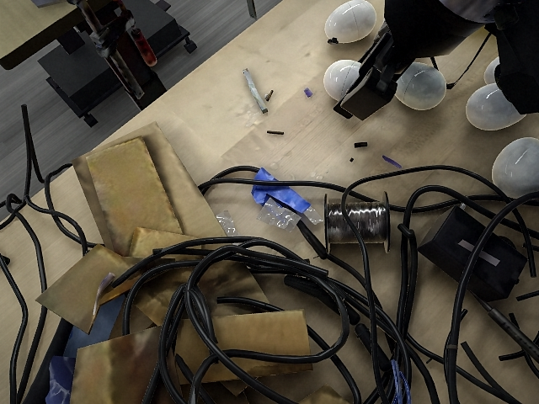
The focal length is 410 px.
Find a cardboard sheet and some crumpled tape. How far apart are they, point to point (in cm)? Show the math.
Cardboard sheet: at (123, 184), depth ≈ 42.9 cm
Crumpled tape: at (271, 215), depth ≈ 40.4 cm
Offset in the image plane ≈ 15.9 cm
Depth offset = 42.9 - 40.4 = 2.5 cm
Straight-line distance = √(offset in the image plane² + depth offset²) = √(15.9² + 2.5²) = 16.1 cm
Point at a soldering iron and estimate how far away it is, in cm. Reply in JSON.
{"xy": [495, 317], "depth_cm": 31.7}
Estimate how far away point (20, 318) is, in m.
0.421
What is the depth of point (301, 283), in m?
0.356
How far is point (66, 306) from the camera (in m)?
0.347
